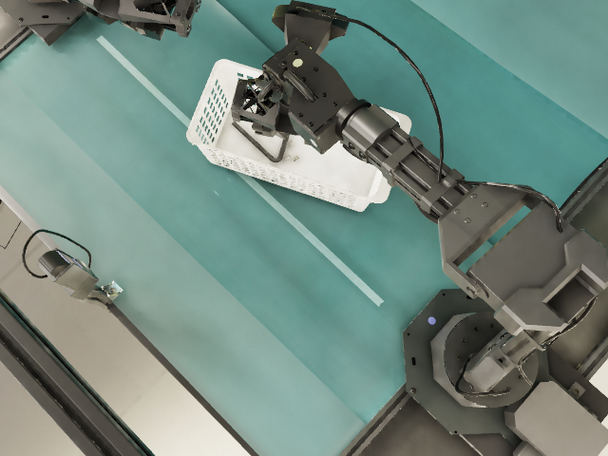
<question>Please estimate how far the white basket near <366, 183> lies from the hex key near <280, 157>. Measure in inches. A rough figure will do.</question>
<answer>Estimated: 6 inches.</answer>
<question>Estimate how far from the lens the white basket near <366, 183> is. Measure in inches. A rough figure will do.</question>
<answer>About 40 inches.</answer>
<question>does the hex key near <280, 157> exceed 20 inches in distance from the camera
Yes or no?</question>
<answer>yes</answer>
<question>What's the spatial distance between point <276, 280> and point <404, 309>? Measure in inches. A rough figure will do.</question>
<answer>That's roughly 8 inches.</answer>
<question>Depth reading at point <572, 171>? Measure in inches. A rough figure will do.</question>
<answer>I'd say 41 inches.</answer>
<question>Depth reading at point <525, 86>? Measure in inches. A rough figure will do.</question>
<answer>Point <525, 86> sits about 42 inches away.</answer>
